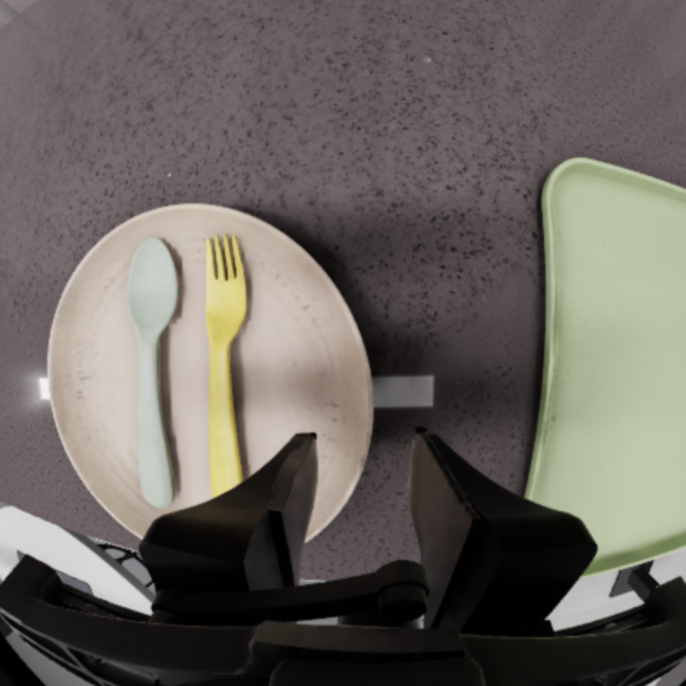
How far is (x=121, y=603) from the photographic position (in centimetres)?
38.0

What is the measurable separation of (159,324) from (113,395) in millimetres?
65

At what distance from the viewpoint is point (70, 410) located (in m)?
0.179

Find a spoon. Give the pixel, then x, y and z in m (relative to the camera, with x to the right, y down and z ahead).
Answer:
(152,272), at (-0.104, -0.039, 0.176)

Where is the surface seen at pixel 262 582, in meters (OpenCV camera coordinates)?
(-0.016, 0.049, 0.060)

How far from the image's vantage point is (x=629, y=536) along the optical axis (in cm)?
17.5

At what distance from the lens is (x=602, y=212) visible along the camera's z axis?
0.164m

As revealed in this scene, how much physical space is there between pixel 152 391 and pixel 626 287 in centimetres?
27.9

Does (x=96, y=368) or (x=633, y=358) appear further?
(x=96, y=368)

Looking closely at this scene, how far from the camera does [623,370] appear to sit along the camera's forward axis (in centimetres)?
16.9

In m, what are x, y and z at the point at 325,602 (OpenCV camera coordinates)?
(-0.002, 0.036, 0.040)

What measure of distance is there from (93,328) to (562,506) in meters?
0.310

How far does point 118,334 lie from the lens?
188 mm

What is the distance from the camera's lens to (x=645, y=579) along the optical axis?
242 millimetres

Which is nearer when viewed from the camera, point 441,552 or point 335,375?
point 441,552

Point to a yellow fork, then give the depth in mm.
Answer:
(219,315), 178 mm

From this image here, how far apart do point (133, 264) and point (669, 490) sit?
0.387m

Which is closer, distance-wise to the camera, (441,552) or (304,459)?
(441,552)

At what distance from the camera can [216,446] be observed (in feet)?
0.572
